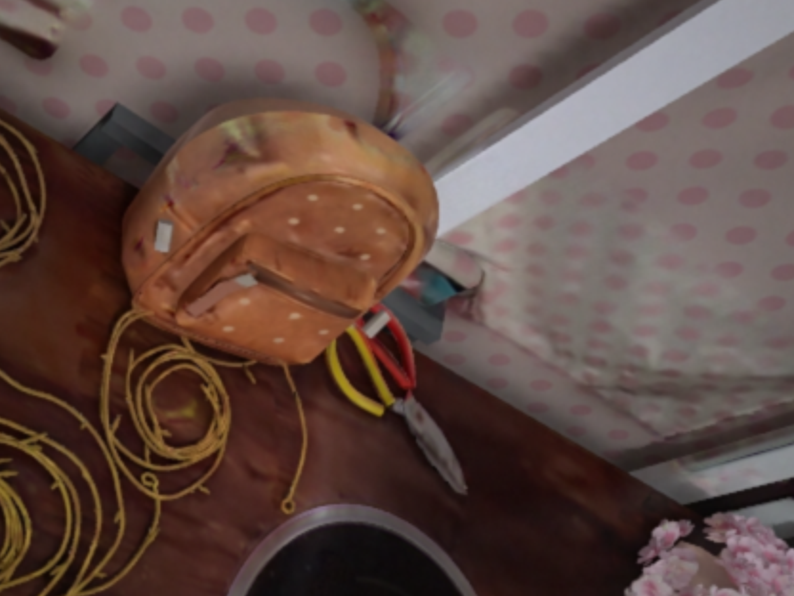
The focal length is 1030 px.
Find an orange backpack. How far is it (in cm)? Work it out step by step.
Pixel: (304, 216)
Endpoints: (163, 156), (375, 305)
Size in pixels = sqrt((375 - 163)^2 + (305 - 156)^2) = 259 px
Real size: about 19.1 cm
Distance = focal length * real size / size in pixels = 1030 * 19.1 / 259 = 76.0 cm
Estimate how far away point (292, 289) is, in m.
0.75
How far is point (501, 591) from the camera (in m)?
0.93
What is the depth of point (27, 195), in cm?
76.1
